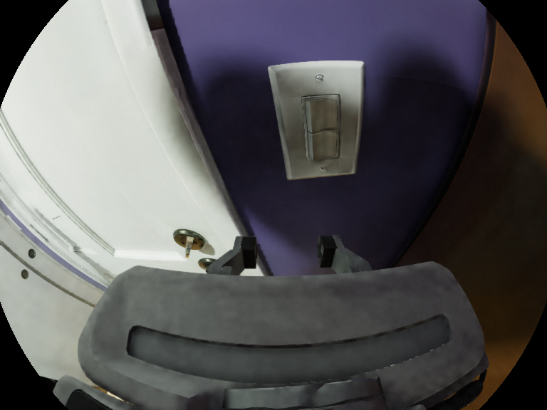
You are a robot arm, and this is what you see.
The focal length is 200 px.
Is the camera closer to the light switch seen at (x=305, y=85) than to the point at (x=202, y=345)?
no
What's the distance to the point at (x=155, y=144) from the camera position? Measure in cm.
18.7
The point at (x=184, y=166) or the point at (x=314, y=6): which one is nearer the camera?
point at (x=314, y=6)
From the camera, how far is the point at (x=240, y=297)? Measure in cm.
8.1
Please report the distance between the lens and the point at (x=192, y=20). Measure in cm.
9.9
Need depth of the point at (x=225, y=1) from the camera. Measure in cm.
9.0
